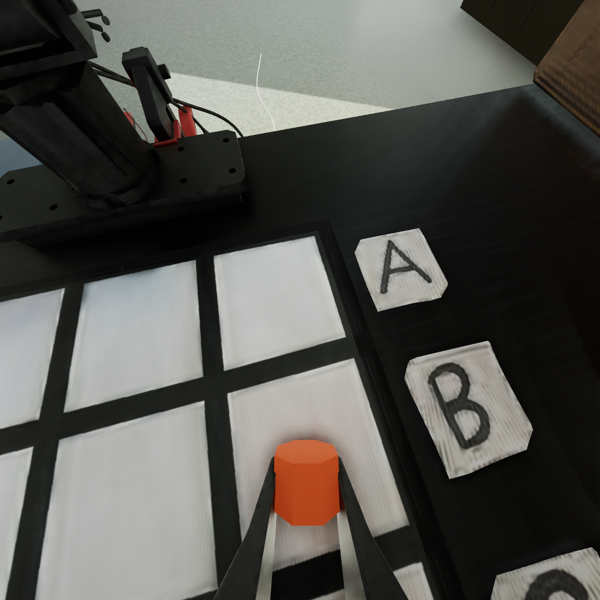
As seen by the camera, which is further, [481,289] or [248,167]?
[248,167]

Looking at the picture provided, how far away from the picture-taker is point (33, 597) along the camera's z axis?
95 mm

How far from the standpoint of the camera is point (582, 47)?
0.618 feet

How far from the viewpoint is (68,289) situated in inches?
5.97

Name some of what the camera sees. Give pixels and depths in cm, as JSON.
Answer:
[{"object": "label", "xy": [381, 262], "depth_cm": 15.3}, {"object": "orange block", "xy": [306, 506], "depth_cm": 7.8}]

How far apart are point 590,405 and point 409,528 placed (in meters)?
0.133

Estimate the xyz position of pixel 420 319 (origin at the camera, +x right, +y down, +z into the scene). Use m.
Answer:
(0.086, 0.014, 0.140)

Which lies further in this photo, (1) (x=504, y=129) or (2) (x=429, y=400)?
(1) (x=504, y=129)

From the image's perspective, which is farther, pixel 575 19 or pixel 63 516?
pixel 575 19

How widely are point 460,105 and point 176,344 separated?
14.95 inches

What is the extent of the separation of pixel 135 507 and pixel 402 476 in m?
0.146

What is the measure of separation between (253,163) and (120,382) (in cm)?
21.5

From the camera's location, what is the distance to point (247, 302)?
14.6 cm

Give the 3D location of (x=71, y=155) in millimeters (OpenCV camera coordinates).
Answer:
(-140, -88, 120)

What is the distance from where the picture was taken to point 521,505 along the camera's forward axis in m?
0.104

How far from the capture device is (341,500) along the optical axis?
3.19 inches

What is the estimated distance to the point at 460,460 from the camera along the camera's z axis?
4.27 inches

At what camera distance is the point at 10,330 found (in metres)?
0.141
